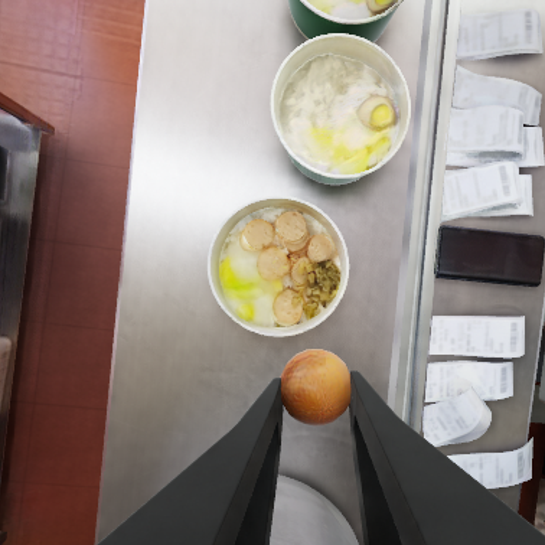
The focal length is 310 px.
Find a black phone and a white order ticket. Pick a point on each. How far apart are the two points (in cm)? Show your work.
Black phone: pixel (506, 261), depth ≈ 43.7 cm
White order ticket: pixel (512, 30), depth ≈ 42.1 cm
Difference across the image ≈ 31.6 cm
Depth difference = 43.7 − 42.1 = 1.6 cm
Distance = √(difference across the image² + depth difference²) = √(31.6² + 1.6²) = 31.6 cm
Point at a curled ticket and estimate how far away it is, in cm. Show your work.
Position in the image: (456, 382)
Opposite edges: (426, 382), (513, 379)
Span in the image = √((513 − 426)² + (382 − 379)²) = 87 px
Actual span ≈ 13.0 cm
Distance = focal length × actual span / span in the image = 310 × 13.0 / 87 = 46.3 cm
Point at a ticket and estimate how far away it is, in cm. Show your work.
Position in the image: (476, 196)
Opposite edges: (442, 194), (518, 181)
Span in the image = √((518 − 442)² + (194 − 181)²) = 77 px
Actual span ≈ 10.6 cm
Distance = focal length × actual span / span in the image = 310 × 10.6 / 77 = 42.7 cm
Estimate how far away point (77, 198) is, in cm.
110.0
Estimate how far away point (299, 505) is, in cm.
37.6
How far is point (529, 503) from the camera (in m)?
1.28
